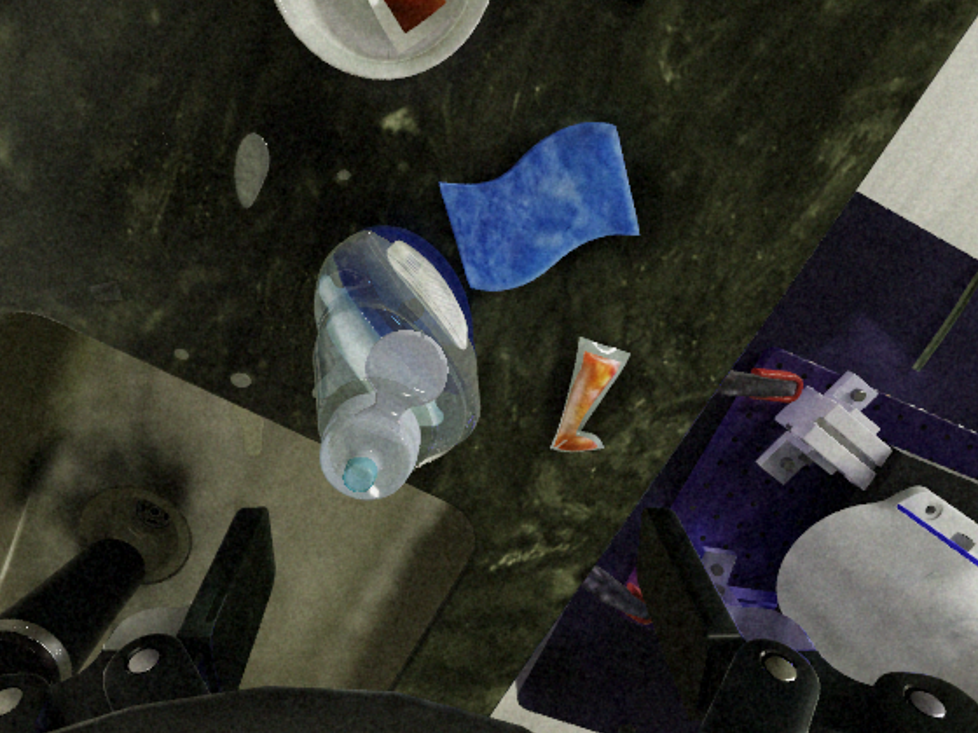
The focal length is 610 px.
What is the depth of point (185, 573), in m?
0.645
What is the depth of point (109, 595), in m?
0.570
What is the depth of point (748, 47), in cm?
36.2
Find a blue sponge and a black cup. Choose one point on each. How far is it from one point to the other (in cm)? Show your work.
Blue sponge: at (500, 236), depth: about 37.5 cm
Black cup: at (44, 613), depth: about 50.5 cm
Offset in the image plane: about 46.7 cm
Depth offset = 50.5 - 37.5 = 13.0 cm
Straight-line distance = sqrt(offset in the image plane^2 + depth offset^2) = sqrt(46.7^2 + 13.0^2) = 48.5 cm
